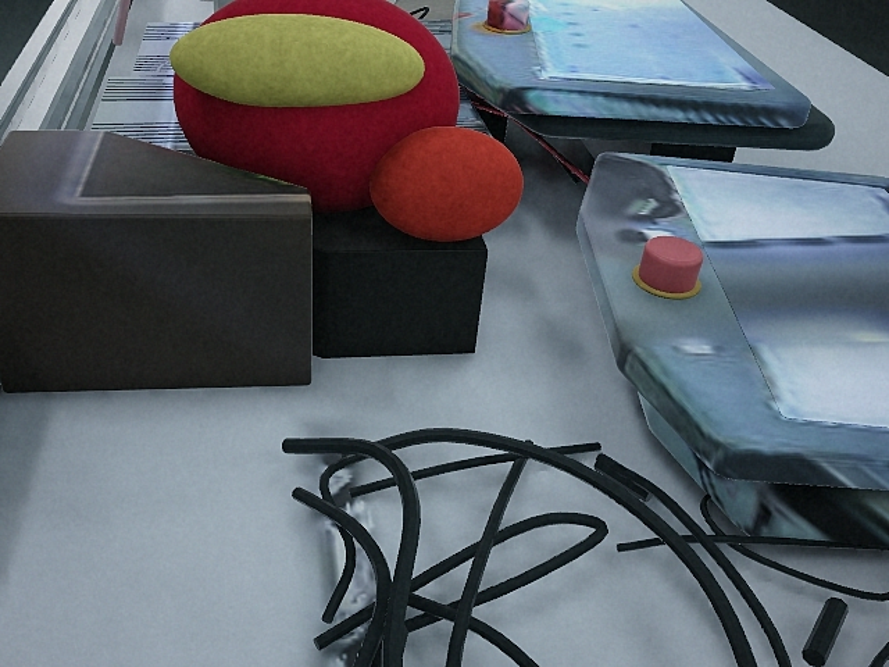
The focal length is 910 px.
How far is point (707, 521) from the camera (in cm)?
40.5
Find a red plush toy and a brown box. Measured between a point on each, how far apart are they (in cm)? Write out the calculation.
Red plush toy: pixel (266, 104), depth ≈ 42.3 cm
Brown box: pixel (84, 238), depth ≈ 40.5 cm
Difference across the image ≈ 10.1 cm
Depth difference = 42.3 - 40.5 = 1.8 cm
Distance = sqrt(difference across the image^2 + depth difference^2) = sqrt(10.1^2 + 1.8^2) = 10.3 cm
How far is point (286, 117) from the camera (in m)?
0.427
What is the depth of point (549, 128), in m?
0.585
